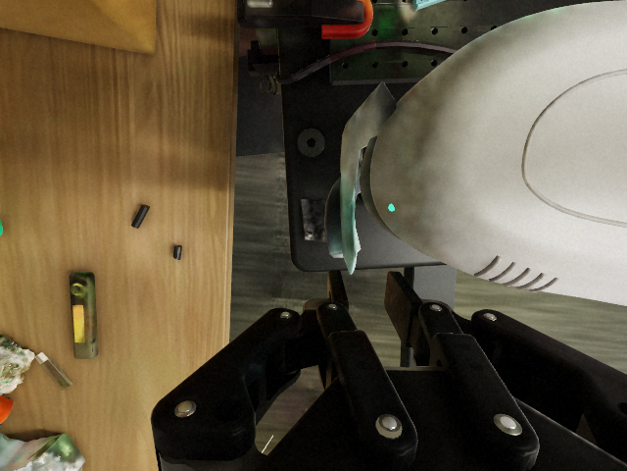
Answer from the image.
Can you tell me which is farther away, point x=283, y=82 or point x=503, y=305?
point x=503, y=305
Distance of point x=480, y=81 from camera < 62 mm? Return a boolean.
false
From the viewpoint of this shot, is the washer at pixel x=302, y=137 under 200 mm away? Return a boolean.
false
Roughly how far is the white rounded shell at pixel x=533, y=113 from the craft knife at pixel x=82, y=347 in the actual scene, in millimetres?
485 mm
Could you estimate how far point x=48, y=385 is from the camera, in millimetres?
401 mm
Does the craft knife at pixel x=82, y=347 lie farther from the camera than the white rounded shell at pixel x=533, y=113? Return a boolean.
true
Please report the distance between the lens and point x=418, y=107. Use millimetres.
101 mm
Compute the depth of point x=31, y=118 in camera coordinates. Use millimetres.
348 mm
